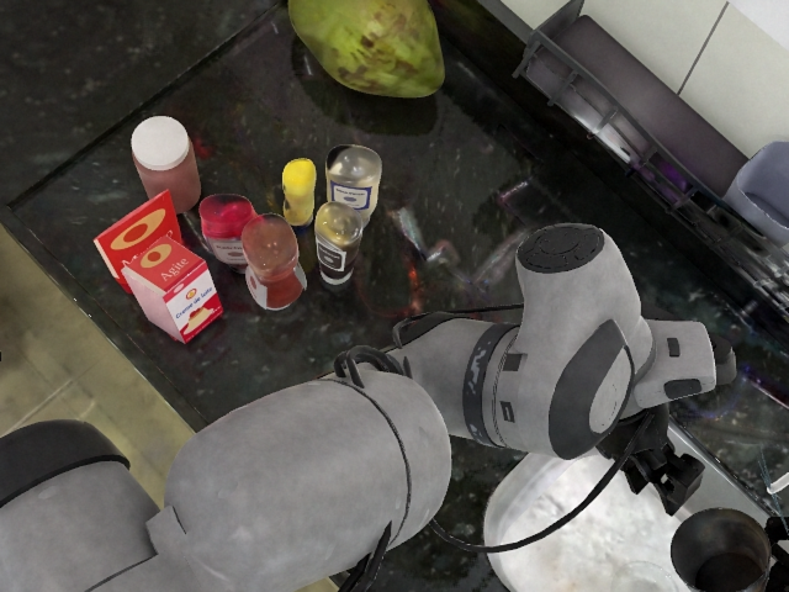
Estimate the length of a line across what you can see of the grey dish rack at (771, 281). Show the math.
True size: about 36.5 cm
Opposite edges: (538, 26), (743, 279)
Size in the image = sqrt((743 - 538)^2 + (279 - 26)^2) = 326 px
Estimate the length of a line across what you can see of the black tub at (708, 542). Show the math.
True size: about 9.8 cm
Opposite edges: (670, 549), (770, 549)
Size in the image = 770 - 670 = 100 px
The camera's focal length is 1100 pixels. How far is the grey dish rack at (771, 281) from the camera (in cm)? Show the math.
Distance = focal length * true size / size in the image = 1100 * 36.5 / 326 = 123.2 cm
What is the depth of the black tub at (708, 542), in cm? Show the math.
Distance = focal length * true size / size in the image = 1100 * 9.8 / 100 = 107.8 cm
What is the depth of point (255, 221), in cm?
123.3
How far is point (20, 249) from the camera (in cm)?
240.5
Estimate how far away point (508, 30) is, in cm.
138.0
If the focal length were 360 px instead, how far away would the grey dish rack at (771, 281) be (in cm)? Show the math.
Distance = focal length * true size / size in the image = 360 * 36.5 / 326 = 40.3 cm
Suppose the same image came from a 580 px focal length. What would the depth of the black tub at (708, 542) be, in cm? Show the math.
Distance = focal length * true size / size in the image = 580 * 9.8 / 100 = 56.8 cm
